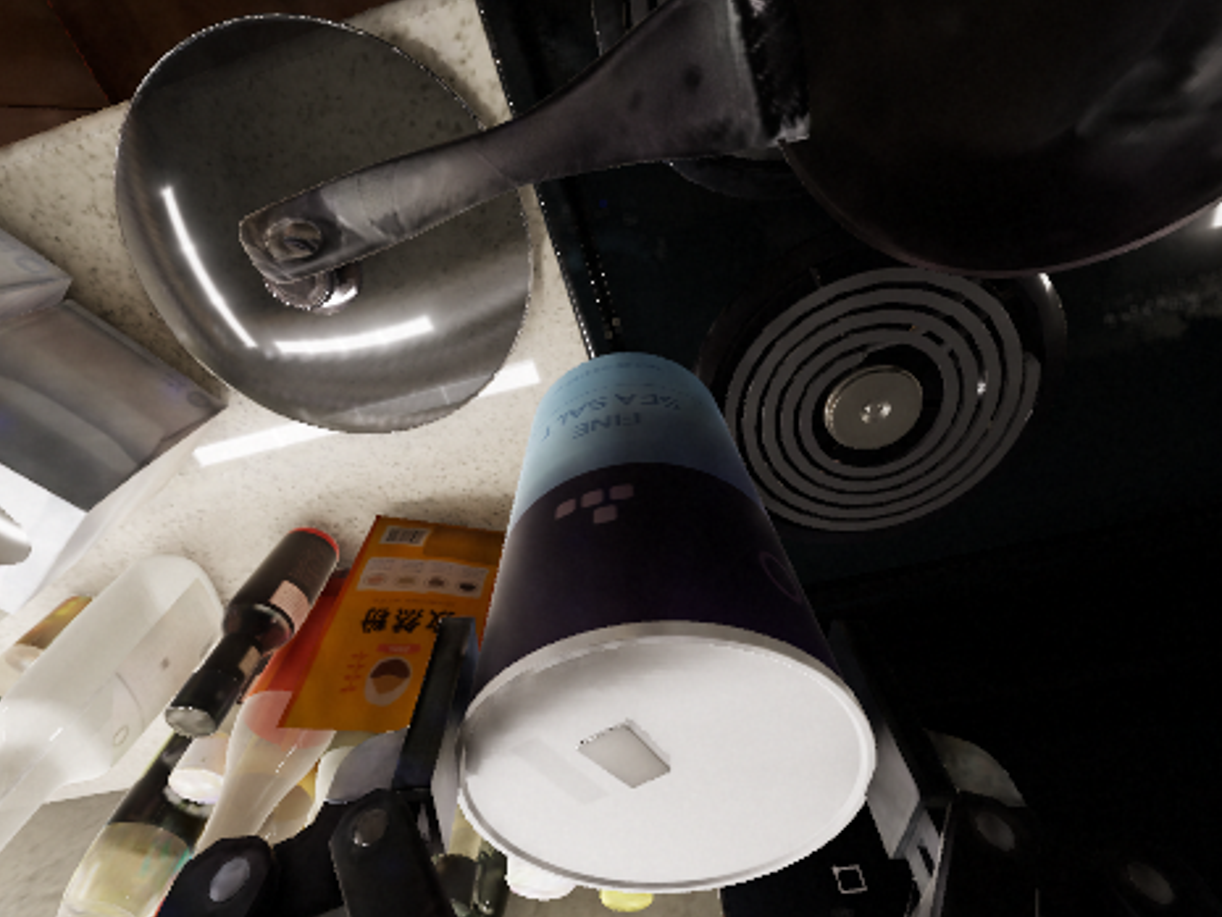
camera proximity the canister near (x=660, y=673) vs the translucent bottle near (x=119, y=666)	The canister.
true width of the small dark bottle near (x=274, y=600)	5.4 cm.
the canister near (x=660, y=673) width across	7.6 cm.
